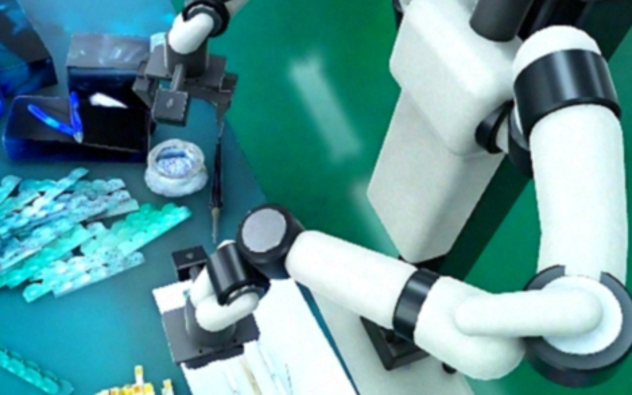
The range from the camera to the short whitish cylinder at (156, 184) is nine hundred ninety-five millimetres.
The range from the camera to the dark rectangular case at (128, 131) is one thousand seventeen millimetres.
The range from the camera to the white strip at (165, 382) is seven hundred ninety-one millimetres.
